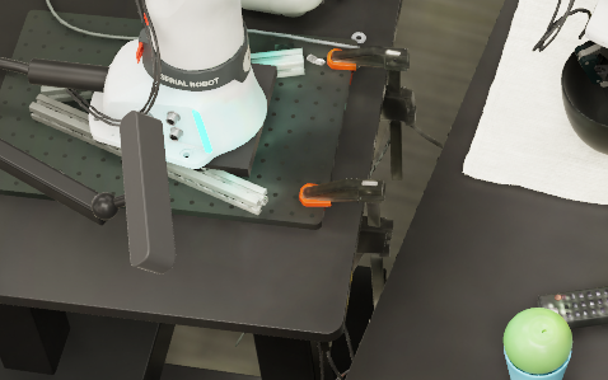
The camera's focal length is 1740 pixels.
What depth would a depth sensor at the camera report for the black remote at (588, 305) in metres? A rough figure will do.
About 2.1 metres.
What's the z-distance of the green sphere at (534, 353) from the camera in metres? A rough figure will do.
Somewhere near 2.0 metres.
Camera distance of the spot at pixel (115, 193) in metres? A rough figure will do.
Roughly 2.2 metres.
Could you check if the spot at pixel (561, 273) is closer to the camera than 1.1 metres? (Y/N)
N.
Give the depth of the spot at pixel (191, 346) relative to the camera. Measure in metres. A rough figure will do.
Roughly 3.0 metres.
